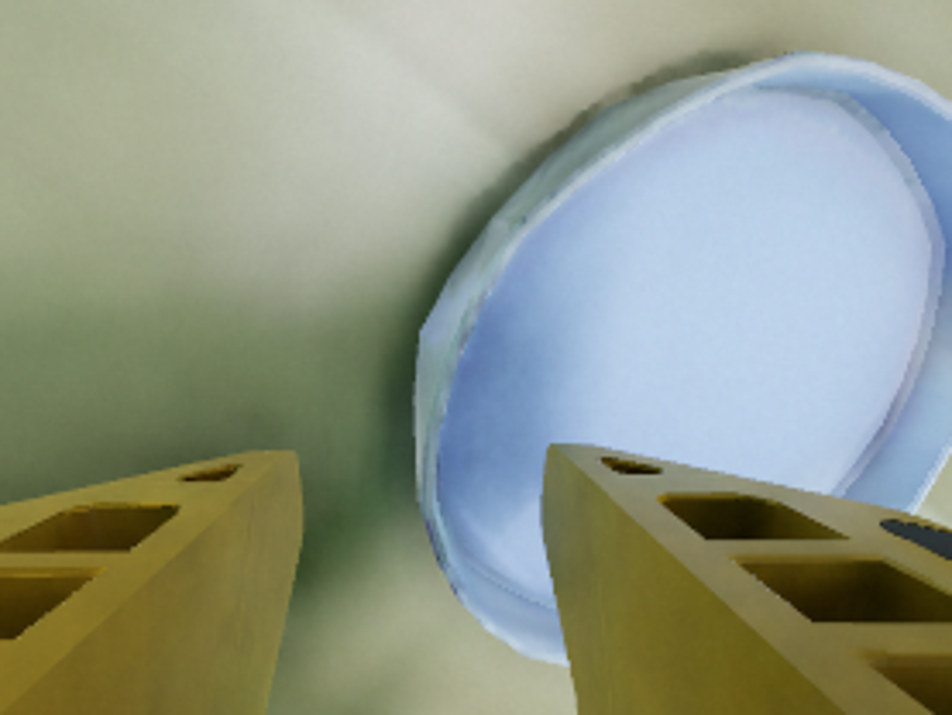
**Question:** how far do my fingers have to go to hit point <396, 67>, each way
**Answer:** Left 0.004 metres, then up 0.055 metres, then forward 0.016 metres.

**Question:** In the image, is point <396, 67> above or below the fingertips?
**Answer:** Above.

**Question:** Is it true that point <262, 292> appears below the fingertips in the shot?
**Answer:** No.

